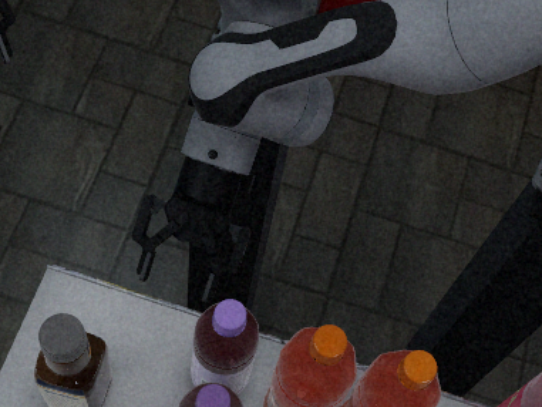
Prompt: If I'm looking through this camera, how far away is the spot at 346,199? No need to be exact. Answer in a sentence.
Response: It's about 2.9 meters away.

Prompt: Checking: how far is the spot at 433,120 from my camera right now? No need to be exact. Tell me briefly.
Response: Estimated at 3.0 meters.

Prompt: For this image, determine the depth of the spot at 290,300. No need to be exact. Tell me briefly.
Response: Around 2.7 meters.

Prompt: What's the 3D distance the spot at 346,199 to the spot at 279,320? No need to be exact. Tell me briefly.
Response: 0.4 meters or so.

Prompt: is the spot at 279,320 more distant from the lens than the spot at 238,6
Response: Yes.

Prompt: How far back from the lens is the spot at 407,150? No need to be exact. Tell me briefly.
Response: Looks like 3.0 meters.

